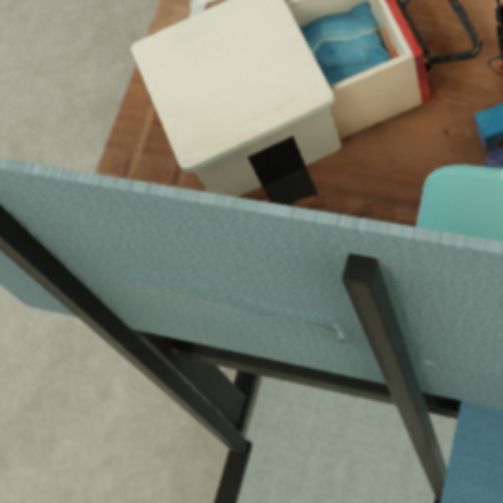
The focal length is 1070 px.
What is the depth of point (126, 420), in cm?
165.8
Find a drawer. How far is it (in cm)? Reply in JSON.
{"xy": [408, 79], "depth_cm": 99.4}
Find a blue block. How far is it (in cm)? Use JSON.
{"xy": [490, 126], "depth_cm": 98.1}
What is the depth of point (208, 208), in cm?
72.2
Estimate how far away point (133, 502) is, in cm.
159.9
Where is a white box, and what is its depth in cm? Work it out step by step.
Pixel: (223, 71)
Edge pixels: (171, 144), (323, 73)
Size in the image = sqrt((323 - 171)^2 + (144 - 73)^2) = 168 px
True size: about 15.0 cm
Distance = focal length * true size / size in the image = 1070 * 15.0 / 168 = 95.5 cm
